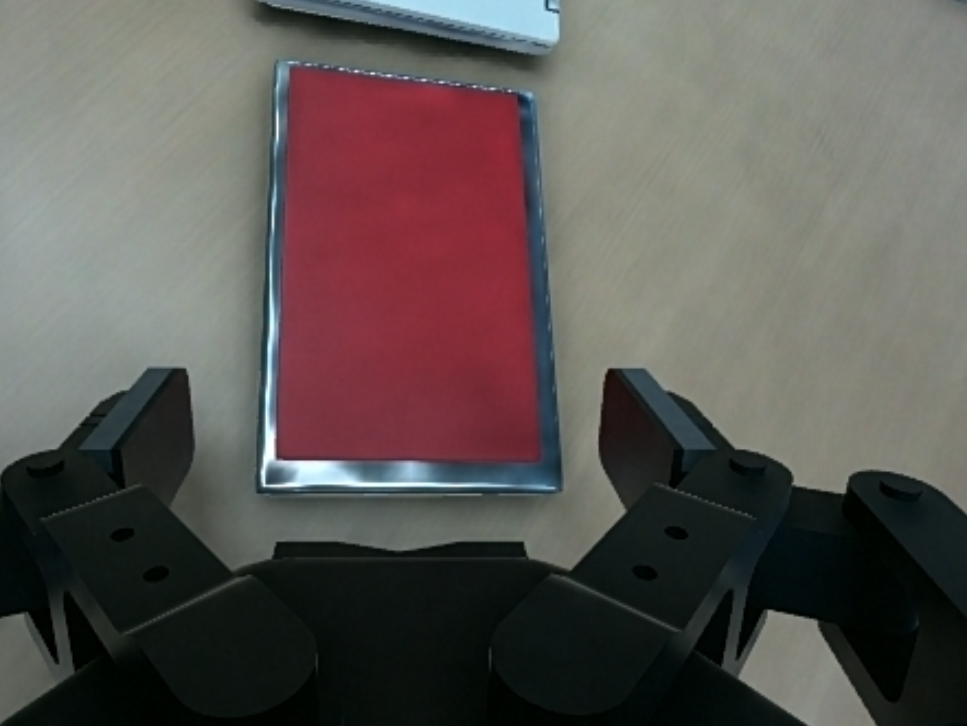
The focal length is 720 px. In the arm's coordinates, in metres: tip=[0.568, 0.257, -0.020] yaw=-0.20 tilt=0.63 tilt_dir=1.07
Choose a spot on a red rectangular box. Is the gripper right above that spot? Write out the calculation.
Red rectangular box: at (415, 216)
Going straight down, the gripper lands at: (369, 419)
Offset right in the picture ≈ 0.013 m
Offset up in the picture ≈ 0.058 m
Picture right, in the arm's axes = (cos(yaw), sin(yaw)) = (cos(-0.20), sin(-0.20)) = (0.980, -0.199)
Picture up, in the arm's axes = (-sin(yaw), cos(yaw)) = (0.199, 0.980)
Move = offset right × picture right + offset up × picture up = 0.013 × (0.980, -0.199) + 0.058 × (0.199, 0.980) = (0.024, 0.054) m
New position = tip + move = (0.568, 0.257) + (0.024, 0.054) = (0.592, 0.311) m
Distance to move = √(0.024² + 0.054²) = 0.059 m
Lined up (within 0.02 m)? 0.059 ≥ 0.02, so no
